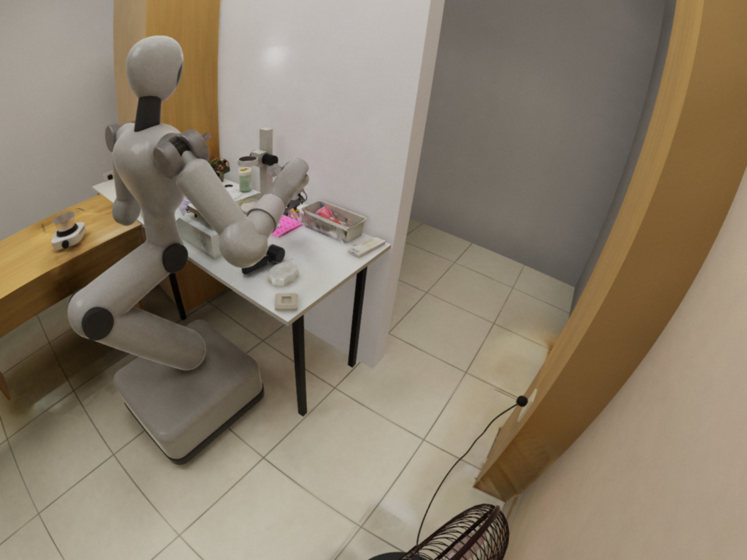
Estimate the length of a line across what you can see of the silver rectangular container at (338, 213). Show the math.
Physical size ≈ 26.3 cm
Opposite edges: (302, 210), (362, 232)
Size in pixels = √((362 - 302)² + (232 - 210)²) = 64 px
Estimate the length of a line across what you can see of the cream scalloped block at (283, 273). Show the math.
Physical size ≈ 11.1 cm
Opposite edges: (268, 281), (298, 266)
Size in pixels = √((298 - 268)² + (281 - 266)²) = 34 px
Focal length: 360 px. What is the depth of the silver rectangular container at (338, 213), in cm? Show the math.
Distance from the camera = focal length × physical size / size in pixels = 360 × 26.3 / 64 = 147.9 cm
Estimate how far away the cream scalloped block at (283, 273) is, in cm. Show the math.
Distance from the camera = focal length × physical size / size in pixels = 360 × 11.1 / 34 = 117.5 cm
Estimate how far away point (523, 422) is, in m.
1.109
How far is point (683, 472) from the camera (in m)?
0.360
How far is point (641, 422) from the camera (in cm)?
59.8
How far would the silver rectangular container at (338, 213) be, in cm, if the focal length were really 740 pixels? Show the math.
Distance from the camera = focal length × physical size / size in pixels = 740 × 26.3 / 64 = 304.1 cm
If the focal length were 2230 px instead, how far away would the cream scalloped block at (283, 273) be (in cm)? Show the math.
Distance from the camera = focal length × physical size / size in pixels = 2230 × 11.1 / 34 = 728.0 cm
